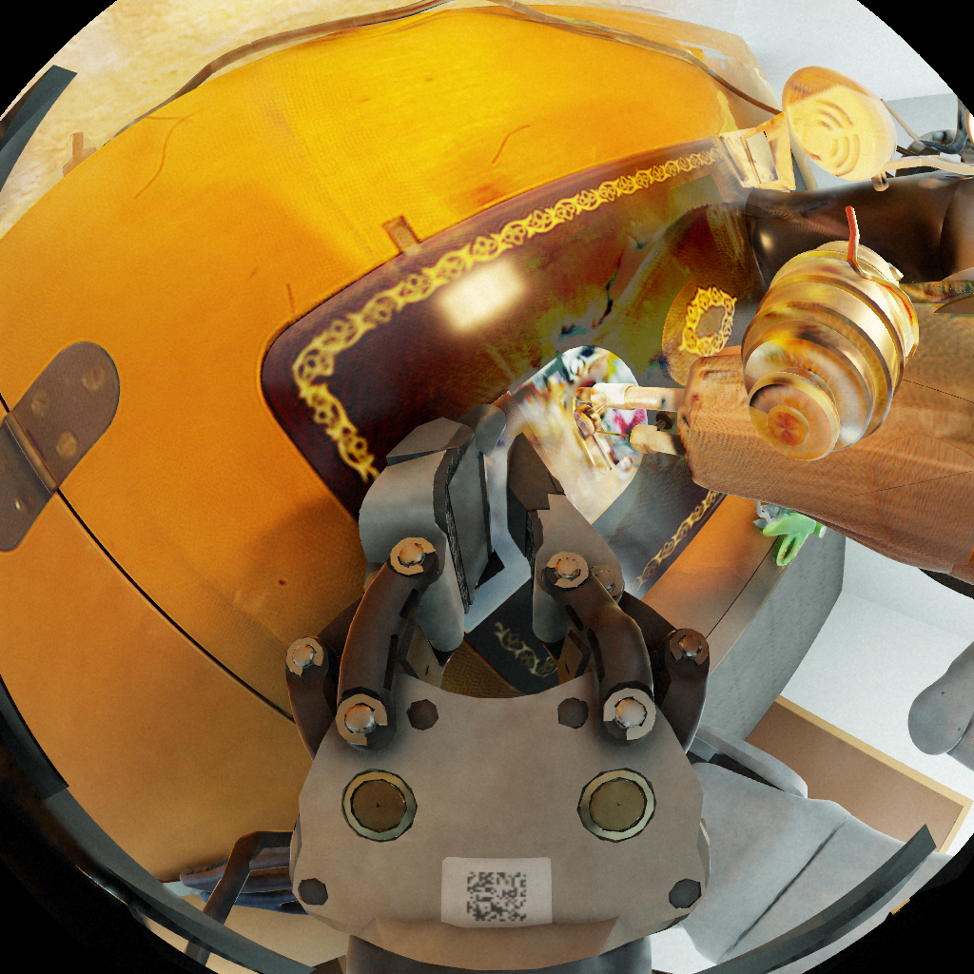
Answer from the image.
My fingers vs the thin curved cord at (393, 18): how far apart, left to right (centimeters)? 3.6 cm to the left.
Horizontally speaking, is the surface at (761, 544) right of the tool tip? yes
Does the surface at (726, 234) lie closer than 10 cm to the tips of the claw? no
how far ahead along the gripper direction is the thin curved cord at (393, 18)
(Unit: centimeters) Approx. 6.3 cm.
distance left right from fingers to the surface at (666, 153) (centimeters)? Maybe 8.3 cm to the right.
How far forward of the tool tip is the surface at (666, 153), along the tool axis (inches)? 5.0 in more.
